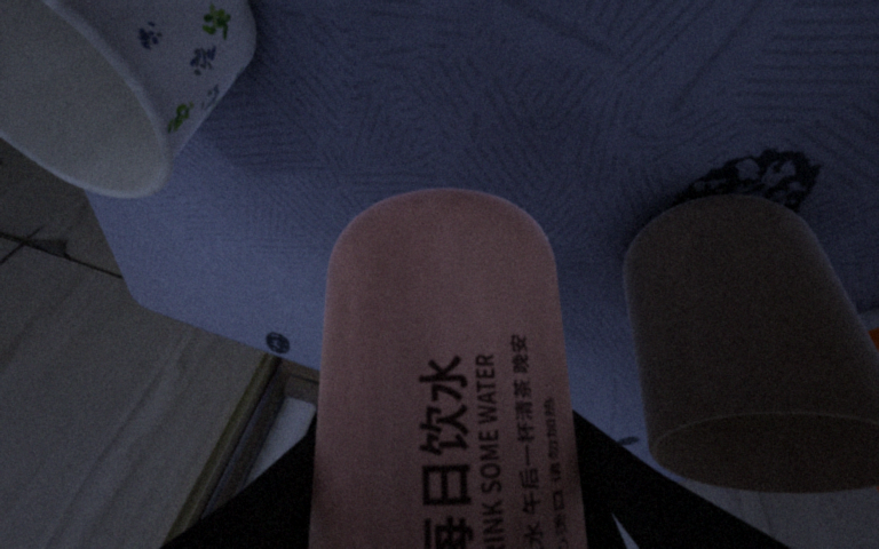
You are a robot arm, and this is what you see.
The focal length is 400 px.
- From the wrist cam's point of view, where is the taupe cylindrical container @ (x=791, y=349) relative to the gripper's aim, horizontally and vertically? (Unit: centimetres)
- Right: 10.7 cm, then up: 1.3 cm.
- Where along the depth axis is the taupe cylindrical container @ (x=791, y=349), counting from the camera? (Unit: centimetres)
- Roughly 12.3 cm.
